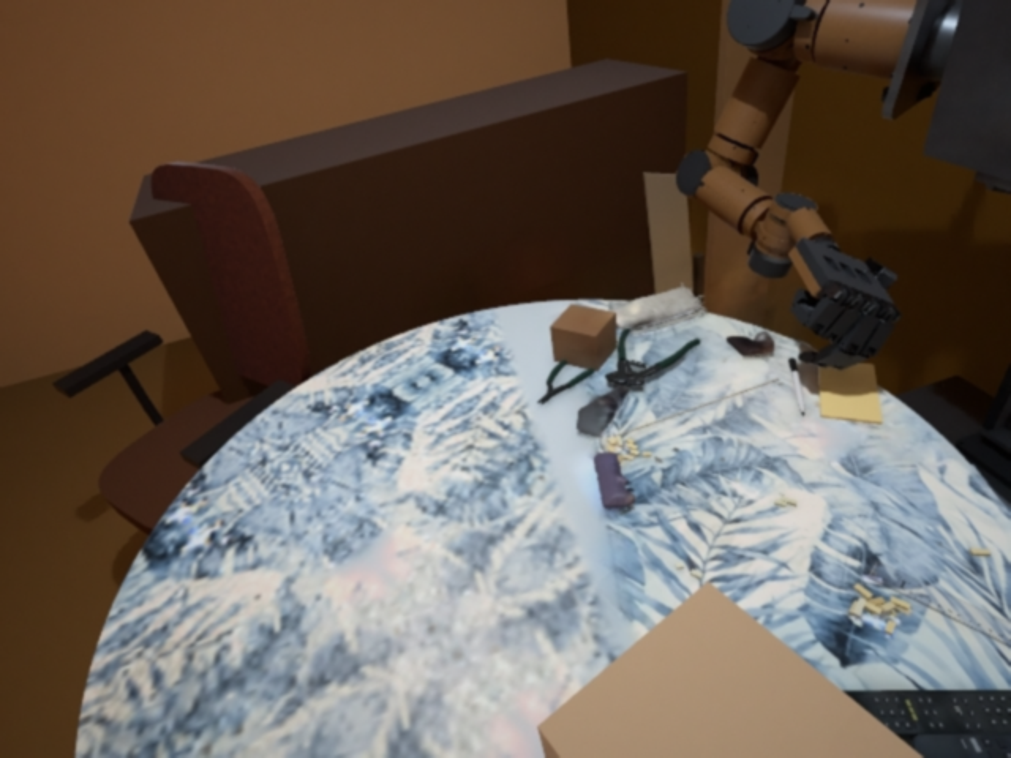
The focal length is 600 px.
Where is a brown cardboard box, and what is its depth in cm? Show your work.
Pixel: (578, 343)
Edge pixels: (577, 366), (589, 308)
Apparent size = √((589 − 577)² + (366 − 308)²) = 59 px
Physical size ≈ 11.0 cm
Distance from the camera = focal length × physical size ÷ apparent size = 600 × 11.0 ÷ 59 = 111.9 cm
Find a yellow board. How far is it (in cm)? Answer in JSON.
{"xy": [836, 392], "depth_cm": 95.3}
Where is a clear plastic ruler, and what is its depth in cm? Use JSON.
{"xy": [950, 605], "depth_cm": 66.4}
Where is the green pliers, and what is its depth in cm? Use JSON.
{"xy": [623, 362], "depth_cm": 107.0}
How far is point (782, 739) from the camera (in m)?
0.478
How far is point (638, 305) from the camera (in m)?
1.195
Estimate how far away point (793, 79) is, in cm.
117.2
